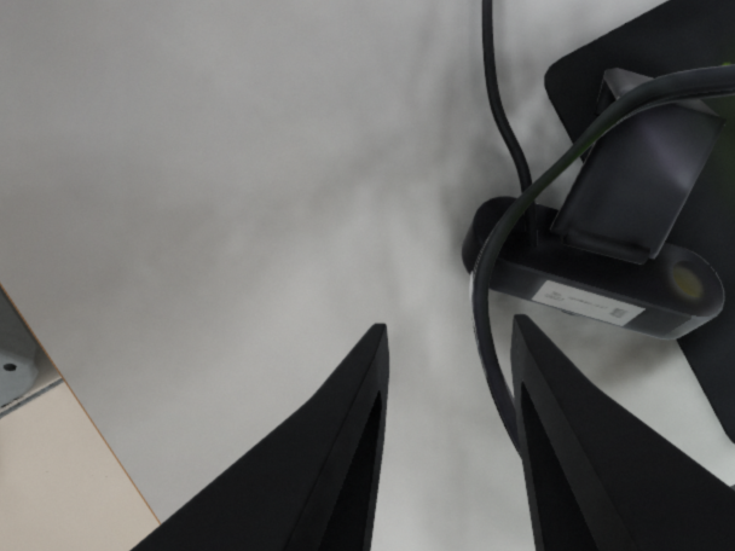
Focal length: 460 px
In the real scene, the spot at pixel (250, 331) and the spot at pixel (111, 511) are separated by 100.3 cm, point to point.
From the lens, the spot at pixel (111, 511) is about 102.0 cm away.
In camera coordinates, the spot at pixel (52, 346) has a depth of 18.6 cm.
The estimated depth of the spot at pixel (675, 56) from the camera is 15.5 cm.
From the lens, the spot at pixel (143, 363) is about 18.6 cm away.
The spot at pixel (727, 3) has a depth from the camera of 15.0 cm.
